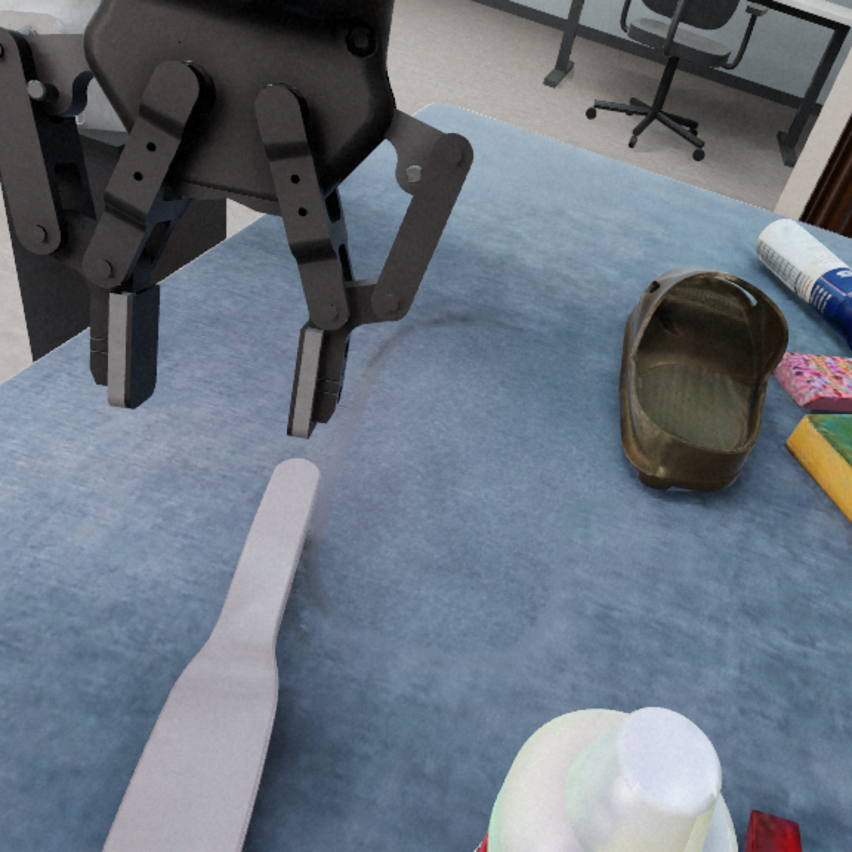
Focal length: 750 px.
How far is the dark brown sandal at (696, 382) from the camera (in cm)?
55.0
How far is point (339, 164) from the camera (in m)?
0.217
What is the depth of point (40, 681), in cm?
28.1
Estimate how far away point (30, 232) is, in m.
0.212
